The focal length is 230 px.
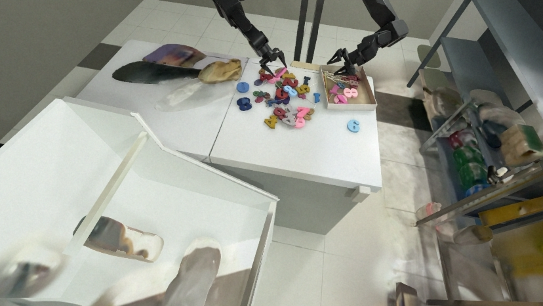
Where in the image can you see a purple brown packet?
[183,59]

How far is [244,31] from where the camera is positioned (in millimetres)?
1010

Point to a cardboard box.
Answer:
(368, 103)

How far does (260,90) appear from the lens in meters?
1.206

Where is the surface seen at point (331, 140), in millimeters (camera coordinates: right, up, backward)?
(274, 58, -1062)

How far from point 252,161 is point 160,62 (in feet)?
2.662

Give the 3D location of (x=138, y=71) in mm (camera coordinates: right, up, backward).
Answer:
(-706, 432, -1237)

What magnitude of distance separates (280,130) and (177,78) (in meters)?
0.622

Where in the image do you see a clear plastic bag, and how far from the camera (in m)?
(214, 90), 1.171 m

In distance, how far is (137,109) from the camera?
1118 mm

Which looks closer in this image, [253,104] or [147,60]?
[253,104]

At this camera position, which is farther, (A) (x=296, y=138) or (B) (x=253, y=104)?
(B) (x=253, y=104)

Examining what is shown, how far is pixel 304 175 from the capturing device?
3.252 feet

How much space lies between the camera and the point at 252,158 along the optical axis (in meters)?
1.000

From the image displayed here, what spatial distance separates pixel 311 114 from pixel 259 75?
377 mm

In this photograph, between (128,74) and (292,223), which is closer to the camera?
(128,74)

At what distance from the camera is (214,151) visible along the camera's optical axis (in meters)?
1.013

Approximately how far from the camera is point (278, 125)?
3.593ft

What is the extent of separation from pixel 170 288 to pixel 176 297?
1.73 inches

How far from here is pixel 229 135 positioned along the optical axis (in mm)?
1057
